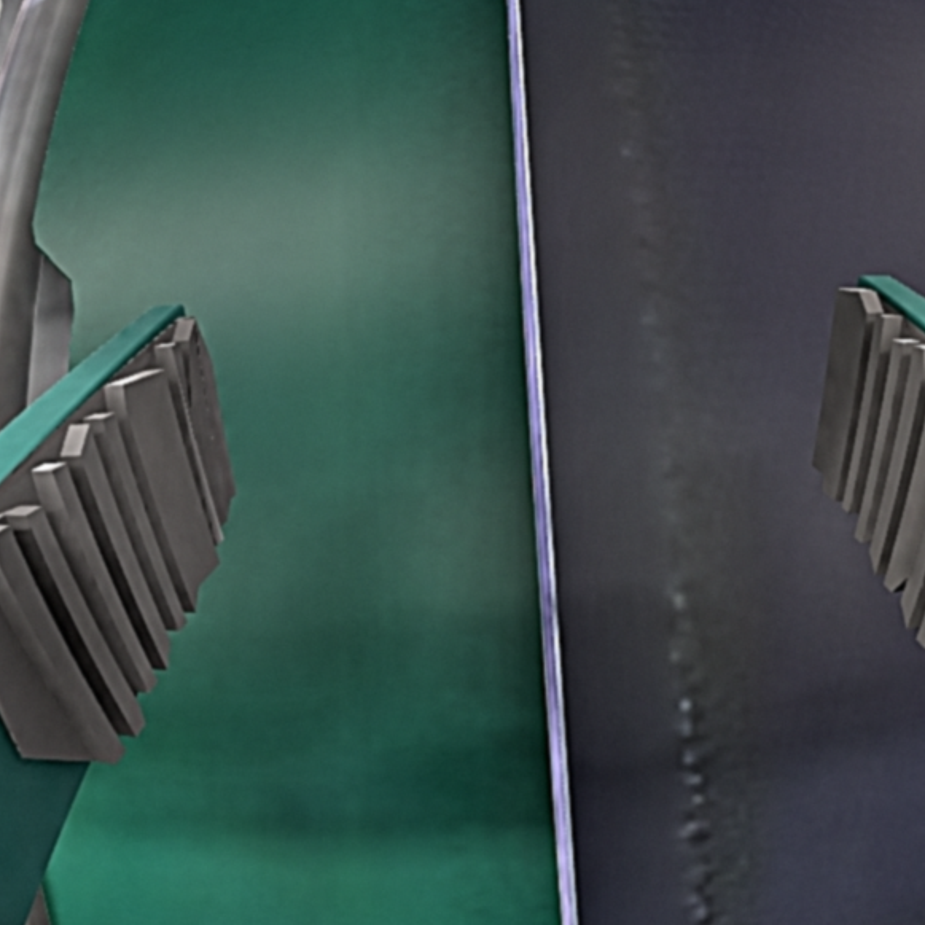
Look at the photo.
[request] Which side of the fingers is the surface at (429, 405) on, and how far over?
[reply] 0.9 inches to the left
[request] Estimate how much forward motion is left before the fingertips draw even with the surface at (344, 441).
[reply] 3.6 inches
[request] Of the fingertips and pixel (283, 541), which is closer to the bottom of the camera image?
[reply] pixel (283, 541)
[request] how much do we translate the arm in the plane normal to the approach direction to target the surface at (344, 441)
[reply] 1.8 inches to the left, 2.3 inches down
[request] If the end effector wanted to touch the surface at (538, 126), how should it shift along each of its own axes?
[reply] 0.3 inches to the right, 0.6 inches up, 5.0 inches forward
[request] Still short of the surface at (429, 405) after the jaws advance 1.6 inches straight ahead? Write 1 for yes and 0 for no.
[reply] 1
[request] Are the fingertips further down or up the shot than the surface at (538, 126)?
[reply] down
